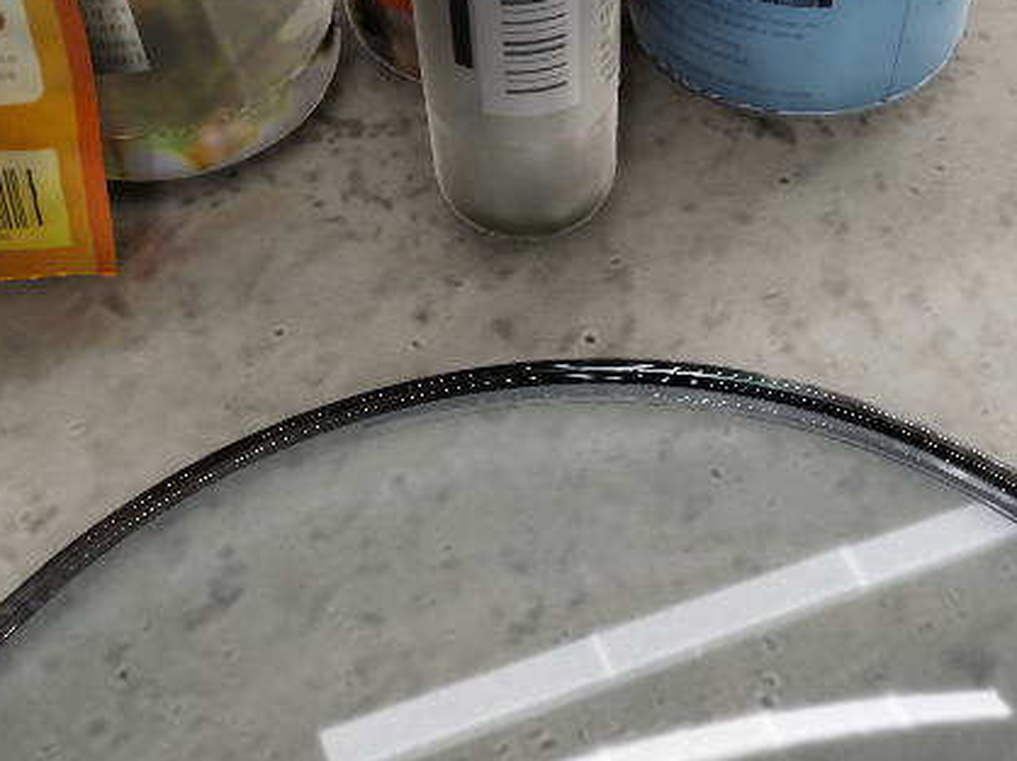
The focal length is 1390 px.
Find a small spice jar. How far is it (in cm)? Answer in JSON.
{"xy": [512, 49], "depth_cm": 26.3}
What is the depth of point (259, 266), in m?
0.308
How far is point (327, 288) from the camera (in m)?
0.304
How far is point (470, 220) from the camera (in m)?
0.308
